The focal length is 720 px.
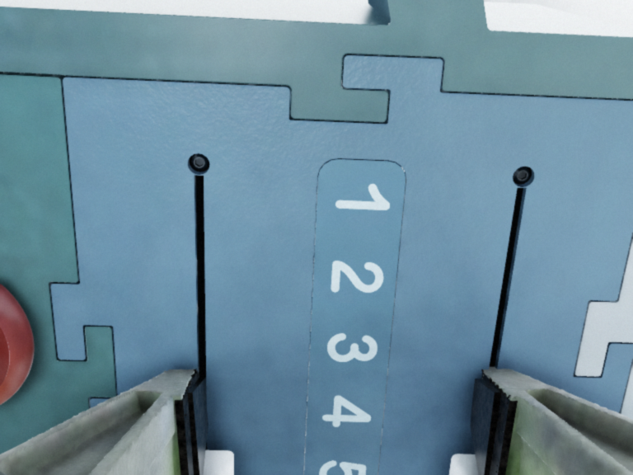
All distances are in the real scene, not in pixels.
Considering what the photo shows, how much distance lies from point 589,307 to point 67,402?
0.336 feet

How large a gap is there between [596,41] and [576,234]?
34 mm

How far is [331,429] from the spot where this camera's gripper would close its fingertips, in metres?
0.006

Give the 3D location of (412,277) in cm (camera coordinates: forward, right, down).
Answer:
(13.3, 1.8, 0.7)

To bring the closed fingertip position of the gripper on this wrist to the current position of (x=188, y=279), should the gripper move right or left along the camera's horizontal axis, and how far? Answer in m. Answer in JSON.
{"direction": "left", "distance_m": 0.028}

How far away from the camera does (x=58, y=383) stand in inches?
5.53

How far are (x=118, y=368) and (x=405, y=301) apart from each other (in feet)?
0.185

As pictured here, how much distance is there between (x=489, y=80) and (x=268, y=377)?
6.9 centimetres

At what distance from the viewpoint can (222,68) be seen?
0.118 metres

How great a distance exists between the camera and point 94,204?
12.7 centimetres

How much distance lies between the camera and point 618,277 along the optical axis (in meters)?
0.133

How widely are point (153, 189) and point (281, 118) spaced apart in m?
0.026

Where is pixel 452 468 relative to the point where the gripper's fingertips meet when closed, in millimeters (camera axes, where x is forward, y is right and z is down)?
(0, 22, 12)

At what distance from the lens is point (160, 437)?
4.49 inches

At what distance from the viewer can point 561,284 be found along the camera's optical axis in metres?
0.134

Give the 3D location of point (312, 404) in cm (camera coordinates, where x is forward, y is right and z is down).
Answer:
(14.3, -0.1, 3.3)

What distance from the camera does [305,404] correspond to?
14.3 cm

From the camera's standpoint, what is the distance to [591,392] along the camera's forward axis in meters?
0.143

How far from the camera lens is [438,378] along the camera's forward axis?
0.141m

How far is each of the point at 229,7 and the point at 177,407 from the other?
0.239 feet

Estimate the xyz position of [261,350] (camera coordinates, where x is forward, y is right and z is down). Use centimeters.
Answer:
(13.8, -1.0, 2.2)
